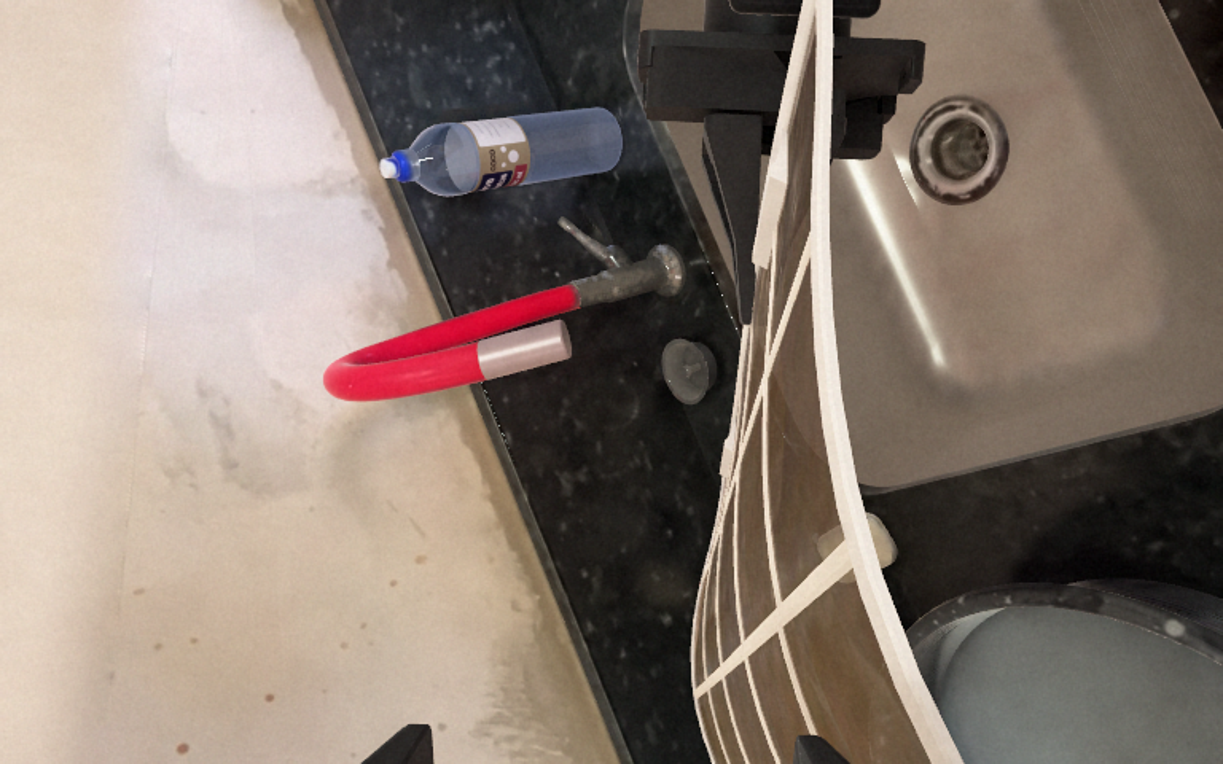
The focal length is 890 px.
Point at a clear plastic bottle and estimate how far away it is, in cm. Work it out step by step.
Position in the image: (491, 142)
Edges: (511, 116), (522, 184)
Apparent size = √((522 - 511)² + (184 - 116)²) = 69 px
Physical size ≈ 5.7 cm
Depth = focal length × physical size / apparent size = 890 × 5.7 / 69 = 73.5 cm
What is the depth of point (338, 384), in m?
0.523
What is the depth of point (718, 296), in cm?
77.9
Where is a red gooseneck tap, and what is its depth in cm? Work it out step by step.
Position in the image: (623, 282)
Edges: (623, 249), (628, 297)
Apparent size = √((628 - 623)² + (297 - 249)²) = 48 px
Physical size ≈ 4.3 cm
Depth = focal length × physical size / apparent size = 890 × 4.3 / 48 = 79.7 cm
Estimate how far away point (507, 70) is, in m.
0.865
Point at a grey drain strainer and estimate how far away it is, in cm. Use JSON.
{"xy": [688, 360], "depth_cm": 82.4}
